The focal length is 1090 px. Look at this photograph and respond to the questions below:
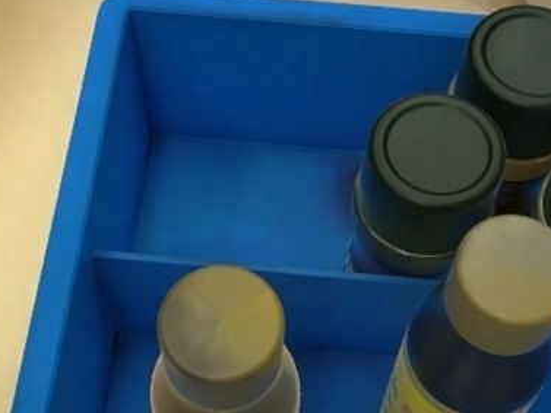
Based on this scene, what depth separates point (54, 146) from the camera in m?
0.429

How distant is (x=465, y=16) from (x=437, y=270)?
0.289 ft

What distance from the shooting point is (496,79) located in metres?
0.318

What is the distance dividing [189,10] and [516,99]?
0.112 m

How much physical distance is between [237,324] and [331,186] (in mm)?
189

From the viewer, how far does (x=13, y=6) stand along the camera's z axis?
0.462m

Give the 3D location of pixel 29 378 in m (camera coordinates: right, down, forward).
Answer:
(-0.066, 0.046, 0.296)

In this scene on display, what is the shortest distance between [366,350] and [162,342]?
0.163m

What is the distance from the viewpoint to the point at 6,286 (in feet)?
1.314

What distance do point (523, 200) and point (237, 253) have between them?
0.105 metres

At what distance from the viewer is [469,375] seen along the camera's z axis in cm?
26.1

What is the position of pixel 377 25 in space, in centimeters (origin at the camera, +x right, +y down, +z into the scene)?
(3.4, -5.9, 35.5)

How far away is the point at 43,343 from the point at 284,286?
0.255 feet

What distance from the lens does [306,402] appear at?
37.4cm

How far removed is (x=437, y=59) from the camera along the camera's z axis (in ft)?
1.200

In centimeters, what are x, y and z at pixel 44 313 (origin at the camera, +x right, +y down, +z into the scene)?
(-6.4, 3.0, 30.5)

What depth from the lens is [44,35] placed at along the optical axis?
1.492ft

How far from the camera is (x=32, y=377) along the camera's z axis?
11.66 inches
